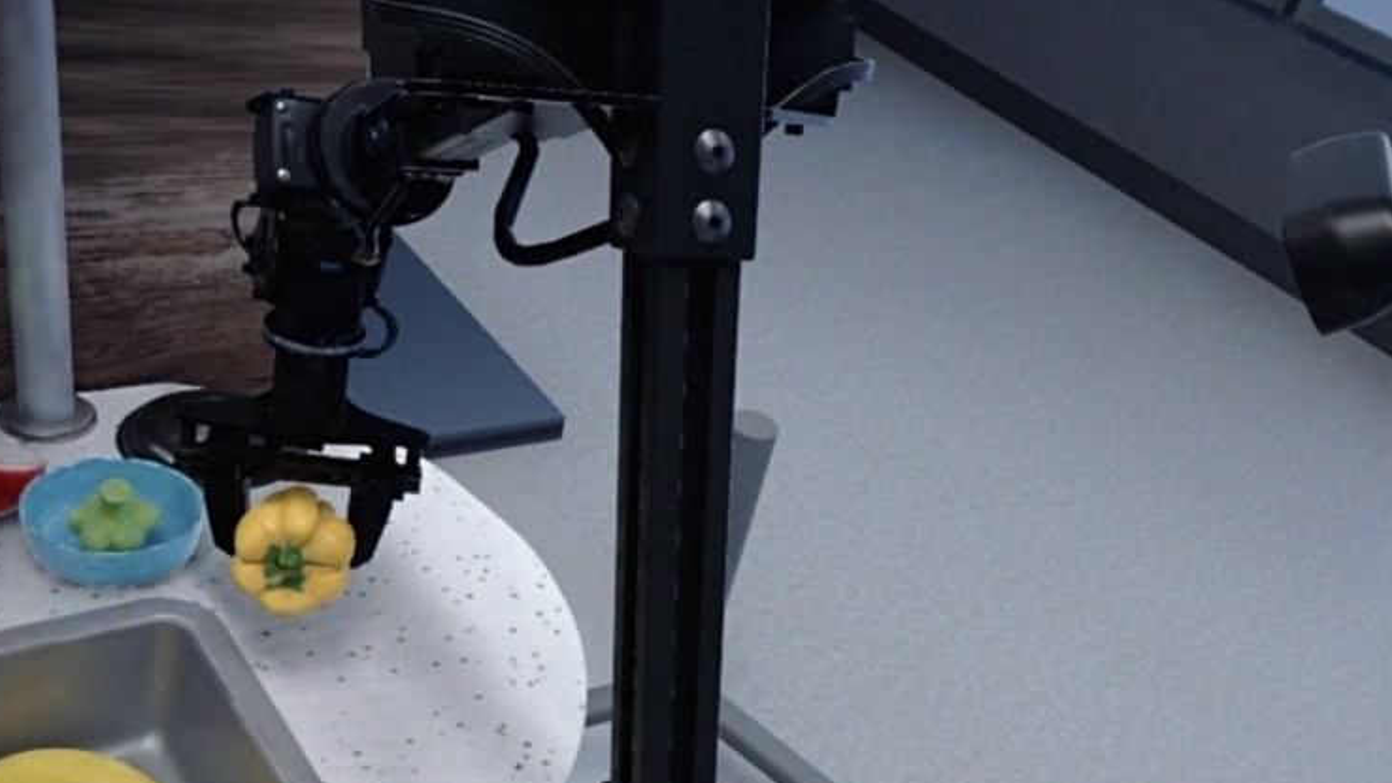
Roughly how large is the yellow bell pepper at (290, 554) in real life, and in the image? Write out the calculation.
Actual size ≈ 5.6 cm
Edge pixels: (250, 595), (335, 510)
Apparent size = √((335 - 250)² + (595 - 510)²) = 120 px
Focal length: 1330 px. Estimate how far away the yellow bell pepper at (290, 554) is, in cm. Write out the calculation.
Distance = focal length × actual size / apparent size = 1330 × 5.6 / 120 = 62.1 cm
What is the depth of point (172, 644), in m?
0.62
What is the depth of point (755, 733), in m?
1.30
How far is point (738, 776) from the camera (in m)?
1.42
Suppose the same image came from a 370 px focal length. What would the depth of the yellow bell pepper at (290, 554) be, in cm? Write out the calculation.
Distance = focal length × actual size / apparent size = 370 × 5.6 / 120 = 17.3 cm
